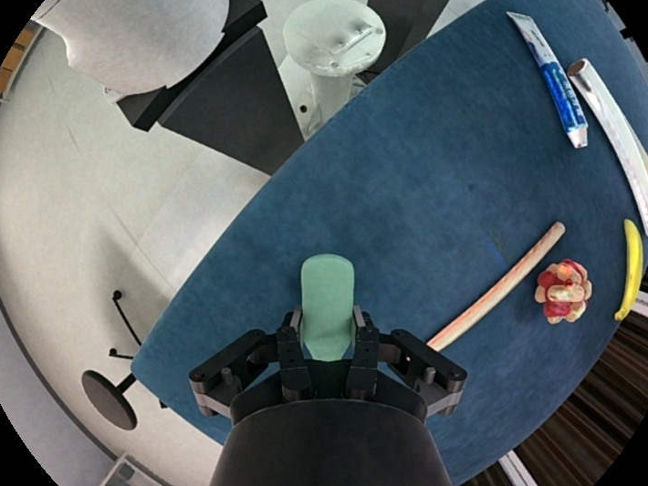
1. I'd like to know the distance between the stool @ (107,407) and pixel (130,380).
I get 19.2 centimetres.
2. What's nearer the camera in this picture, the wooden drumstick @ (441,338) or the light green brush @ (330,308)?
The nearer one is the light green brush.
3. Now determine: the stool @ (107,407) or pixel (130,380), which is farther from the camera?
pixel (130,380)
4. Has pixel (229,336) got more than 10 centimetres of space between it and the camera? Write 1 for yes and 0 for no.
1
